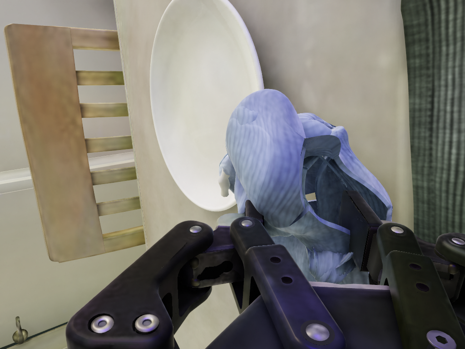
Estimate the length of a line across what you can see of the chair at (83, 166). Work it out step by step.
True size ≈ 41.6 cm
Opposite edges: (59, 26), (98, 254)
Size in pixels = √((98 - 59)² + (254 - 26)²) = 231 px
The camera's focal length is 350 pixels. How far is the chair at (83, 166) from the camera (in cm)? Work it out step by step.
Depth = focal length · true size / size in pixels = 350 · 41.6 / 231 = 63.0 cm
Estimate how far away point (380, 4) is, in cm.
18.6
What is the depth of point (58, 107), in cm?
60.6
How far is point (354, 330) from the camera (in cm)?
8.2
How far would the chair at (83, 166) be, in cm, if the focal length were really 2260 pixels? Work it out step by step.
Depth = focal length · true size / size in pixels = 2260 · 41.6 / 231 = 407.0 cm
